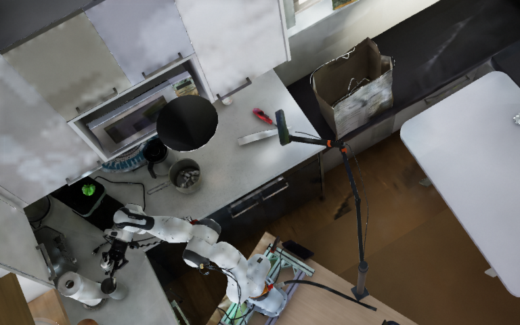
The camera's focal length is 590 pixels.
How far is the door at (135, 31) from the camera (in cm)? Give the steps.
Real span ≈ 28.4 cm
Edges: (107, 47), (177, 8)
Span in the image = sqrt((177 - 107)^2 + (47 - 8)^2) = 80 px
Distance = focal length * real span / span in the image = 590 * 28.4 / 80 = 209.4 cm
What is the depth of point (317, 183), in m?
3.663
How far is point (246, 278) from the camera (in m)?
2.663
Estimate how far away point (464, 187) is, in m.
3.145
